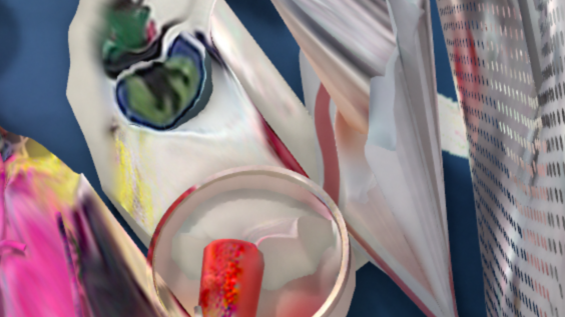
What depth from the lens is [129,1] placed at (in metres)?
0.946

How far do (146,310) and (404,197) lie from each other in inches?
7.29

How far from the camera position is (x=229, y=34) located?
2.876ft

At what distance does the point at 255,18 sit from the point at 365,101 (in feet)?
0.774

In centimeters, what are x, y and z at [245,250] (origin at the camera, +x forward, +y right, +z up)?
(79.9, -2.1, -5.4)

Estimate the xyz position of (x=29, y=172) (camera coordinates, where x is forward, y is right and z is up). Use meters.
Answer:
(0.859, -0.159, -0.009)

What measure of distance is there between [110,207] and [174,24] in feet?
0.428

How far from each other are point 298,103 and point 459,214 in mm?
124

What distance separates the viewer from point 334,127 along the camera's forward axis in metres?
0.798

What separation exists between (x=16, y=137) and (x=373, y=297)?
25.9cm

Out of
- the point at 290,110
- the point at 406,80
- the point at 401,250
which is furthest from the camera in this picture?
the point at 290,110

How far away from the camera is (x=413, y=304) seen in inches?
32.83

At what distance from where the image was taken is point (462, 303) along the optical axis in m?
0.831

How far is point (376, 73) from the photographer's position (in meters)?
0.688

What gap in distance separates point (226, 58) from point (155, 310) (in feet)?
0.576

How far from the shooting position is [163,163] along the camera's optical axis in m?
0.856

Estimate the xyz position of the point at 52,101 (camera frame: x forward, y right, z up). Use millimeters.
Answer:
(928, -157, 39)

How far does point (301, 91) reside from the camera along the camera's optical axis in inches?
35.83

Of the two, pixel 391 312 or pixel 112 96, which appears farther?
pixel 112 96

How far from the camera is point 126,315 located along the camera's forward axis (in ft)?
2.627

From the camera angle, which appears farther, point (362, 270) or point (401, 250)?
point (362, 270)

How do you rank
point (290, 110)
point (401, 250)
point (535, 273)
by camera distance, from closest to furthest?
point (535, 273), point (401, 250), point (290, 110)

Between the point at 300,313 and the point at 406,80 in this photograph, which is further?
the point at 300,313
